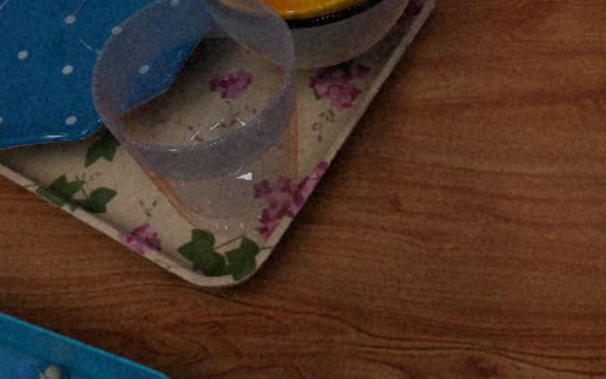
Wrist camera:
Question: What depth would a depth sensor at the camera report for the clear cup at x=230, y=49, in cm?
Answer: about 36.0 centimeters

Question: What's the distance from my viewpoint to the spot at x=450, y=208, in cm?
Answer: about 37.8 centimeters

Question: What's the depth to the spot at x=367, y=367, in cm?
Answer: about 34.5 centimeters

Question: Give me the range from the camera to the spot at x=288, y=264. (Unit: cm)
Answer: about 37.3 centimeters

